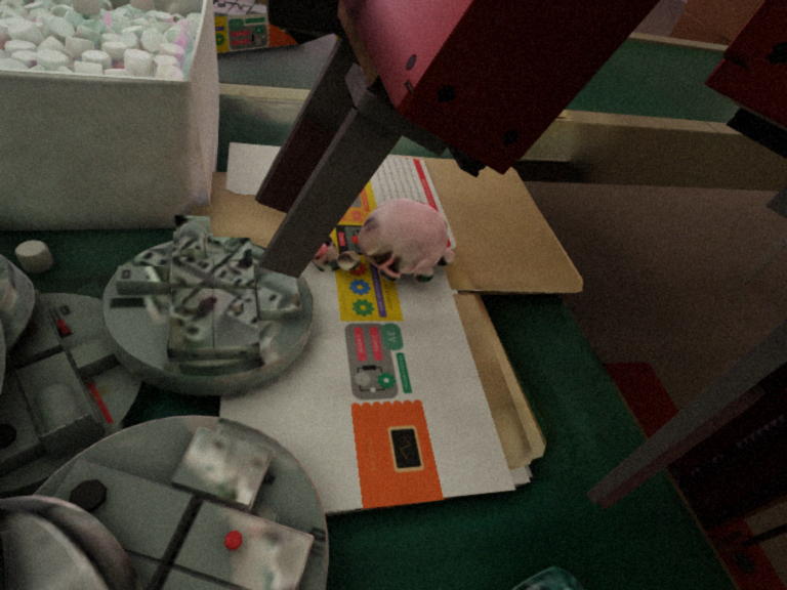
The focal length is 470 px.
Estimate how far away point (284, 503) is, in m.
0.190
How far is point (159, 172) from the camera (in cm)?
31.4
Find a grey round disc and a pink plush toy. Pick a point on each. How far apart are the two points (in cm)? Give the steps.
Grey round disc: pixel (190, 292), depth ≈ 25.2 cm
Pink plush toy: pixel (383, 232), depth ≈ 31.4 cm
Offset across the image ≈ 11.1 cm
Depth offset = 31.4 − 25.2 = 6.2 cm
Total distance = √(offset across the image² + depth offset²) = √(11.1² + 6.2²) = 12.7 cm
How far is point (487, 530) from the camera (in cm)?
24.3
